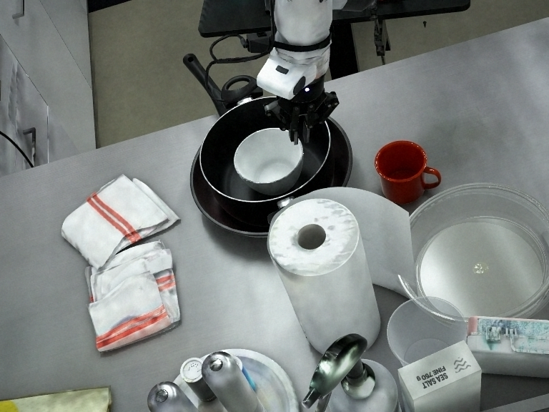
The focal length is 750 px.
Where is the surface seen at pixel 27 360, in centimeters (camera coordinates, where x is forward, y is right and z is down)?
(134.6, -44.3, 27.6)

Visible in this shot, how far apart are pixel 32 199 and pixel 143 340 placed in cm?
44.2

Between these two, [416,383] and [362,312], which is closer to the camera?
[416,383]

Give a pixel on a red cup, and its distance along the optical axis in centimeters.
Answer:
(397, 164), 139.7 centimeters

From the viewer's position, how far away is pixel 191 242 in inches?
55.85

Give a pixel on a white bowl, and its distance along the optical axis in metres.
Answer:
(279,164), 1.461 metres

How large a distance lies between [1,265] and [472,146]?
942 millimetres

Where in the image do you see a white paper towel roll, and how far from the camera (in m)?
(339, 227), 1.035 m

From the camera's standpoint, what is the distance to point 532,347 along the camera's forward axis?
1041mm

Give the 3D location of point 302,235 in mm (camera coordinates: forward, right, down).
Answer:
(1060, 39, 42)

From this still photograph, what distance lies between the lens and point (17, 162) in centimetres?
197.3

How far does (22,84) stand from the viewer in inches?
85.79

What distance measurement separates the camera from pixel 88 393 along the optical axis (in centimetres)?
127.4

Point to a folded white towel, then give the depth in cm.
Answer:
(149, 299), 133.9 cm

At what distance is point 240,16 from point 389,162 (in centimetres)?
55.0

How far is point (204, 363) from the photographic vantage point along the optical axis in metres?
1.03

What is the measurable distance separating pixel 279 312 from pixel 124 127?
1806mm

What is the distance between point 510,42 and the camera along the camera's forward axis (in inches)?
60.53

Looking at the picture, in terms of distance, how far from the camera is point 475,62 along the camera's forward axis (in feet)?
5.01

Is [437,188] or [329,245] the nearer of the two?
[329,245]

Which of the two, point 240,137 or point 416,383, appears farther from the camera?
point 240,137
